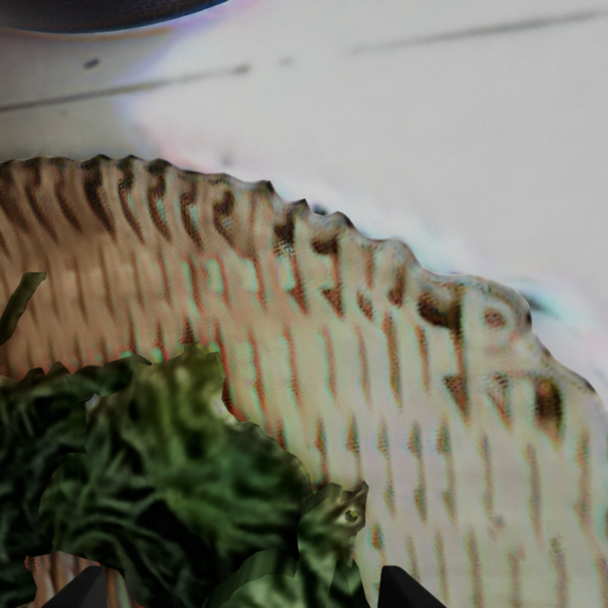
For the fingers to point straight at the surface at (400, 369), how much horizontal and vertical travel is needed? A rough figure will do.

right: 2 inches, up: 0 inches

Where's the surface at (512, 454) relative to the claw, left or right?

right

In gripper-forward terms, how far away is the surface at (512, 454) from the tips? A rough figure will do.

3 inches

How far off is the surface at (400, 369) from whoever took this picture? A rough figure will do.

7 inches

